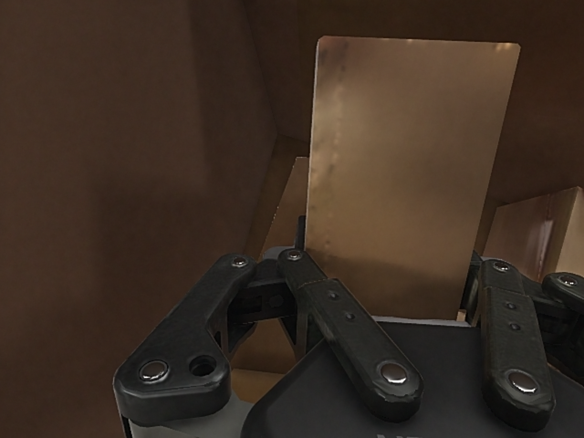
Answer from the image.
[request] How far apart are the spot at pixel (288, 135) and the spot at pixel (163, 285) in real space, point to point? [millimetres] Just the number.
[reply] 428
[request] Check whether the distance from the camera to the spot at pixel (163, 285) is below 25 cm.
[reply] No
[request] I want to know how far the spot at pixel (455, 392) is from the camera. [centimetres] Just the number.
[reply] 7.4
